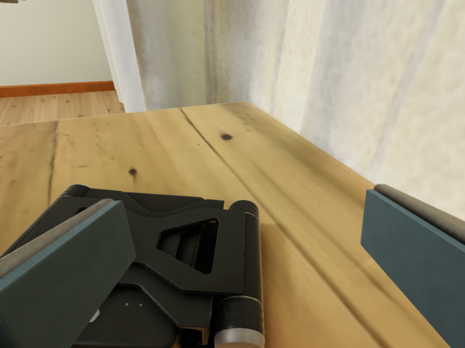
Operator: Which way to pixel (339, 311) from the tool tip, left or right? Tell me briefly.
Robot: For pixel (339, 311), it's right.
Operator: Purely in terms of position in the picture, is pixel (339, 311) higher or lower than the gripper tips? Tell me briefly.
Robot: Pixel (339, 311) is lower in the picture.
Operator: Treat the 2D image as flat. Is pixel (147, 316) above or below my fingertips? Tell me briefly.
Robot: In the 2D image, pixel (147, 316) is below the fingertips.
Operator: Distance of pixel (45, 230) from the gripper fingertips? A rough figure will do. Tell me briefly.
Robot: Around 11 cm to pixel (45, 230).
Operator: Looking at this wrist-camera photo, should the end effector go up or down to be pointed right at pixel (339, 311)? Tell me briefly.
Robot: Direction: down.
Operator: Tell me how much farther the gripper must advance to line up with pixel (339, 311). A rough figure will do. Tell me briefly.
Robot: 3 cm ahead.
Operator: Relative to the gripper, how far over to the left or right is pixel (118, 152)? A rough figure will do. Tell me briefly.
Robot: From here, 13 cm left.
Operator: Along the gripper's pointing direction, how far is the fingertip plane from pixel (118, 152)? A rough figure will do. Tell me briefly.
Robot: 17 cm or so.
